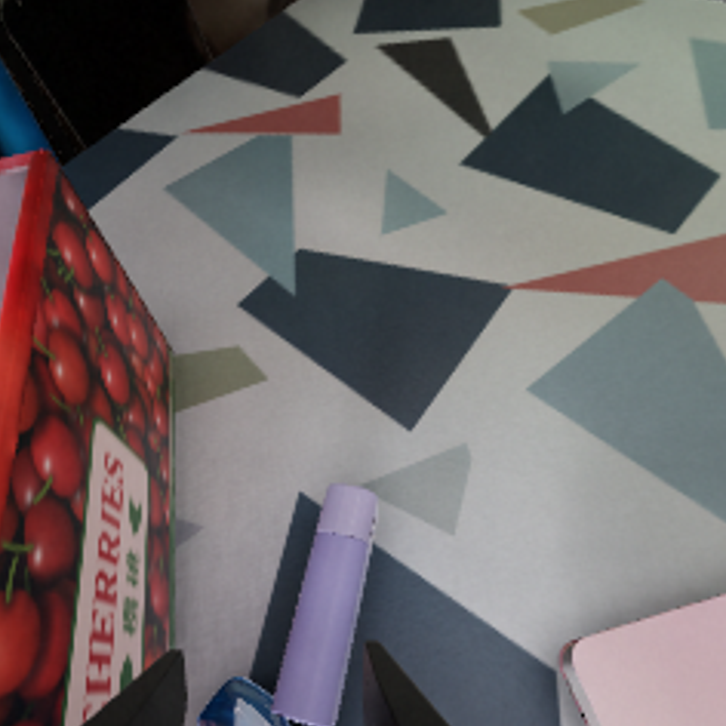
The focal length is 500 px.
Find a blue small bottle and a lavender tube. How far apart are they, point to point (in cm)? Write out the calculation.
Blue small bottle: pixel (241, 715), depth ~ 18.0 cm
Lavender tube: pixel (336, 586), depth ~ 17.8 cm
Offset across the image ~ 5.9 cm
Depth offset = 18.0 - 17.8 = 0.2 cm
Total distance = sqrt(offset across the image**2 + depth offset**2) = sqrt(5.9**2 + 0.2**2) = 5.9 cm
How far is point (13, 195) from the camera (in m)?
0.19
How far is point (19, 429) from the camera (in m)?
0.13
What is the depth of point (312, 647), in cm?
16.9
